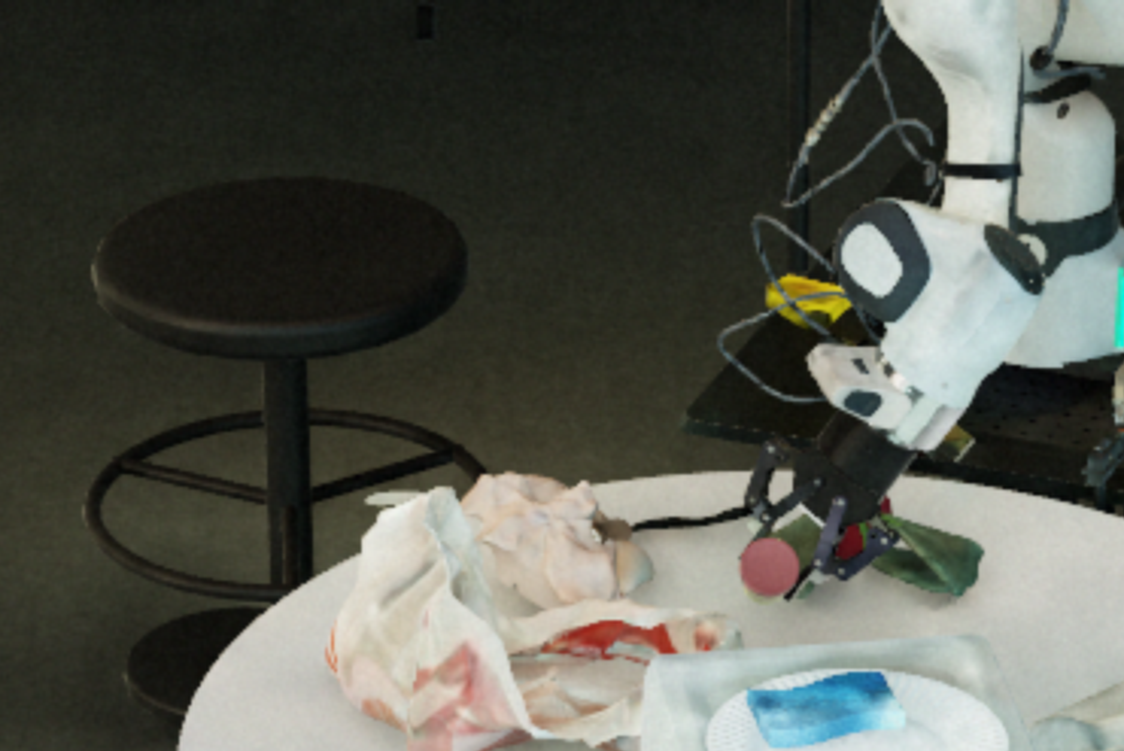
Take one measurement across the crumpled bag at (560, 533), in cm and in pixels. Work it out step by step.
Real span ≈ 10.7 cm
Endpoints: (503, 583), (597, 501)
Span in pixels = sqrt((597 - 503)^2 + (583 - 501)^2) = 125 px
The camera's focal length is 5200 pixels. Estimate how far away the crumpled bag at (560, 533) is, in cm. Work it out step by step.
Depth = focal length * real span / span in pixels = 5200 * 10.7 / 125 = 445.1 cm
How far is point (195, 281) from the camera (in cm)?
554.1
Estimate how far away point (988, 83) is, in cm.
431.5
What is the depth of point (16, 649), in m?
6.040
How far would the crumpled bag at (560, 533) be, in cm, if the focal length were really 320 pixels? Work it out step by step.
Depth = focal length * real span / span in pixels = 320 * 10.7 / 125 = 27.4 cm
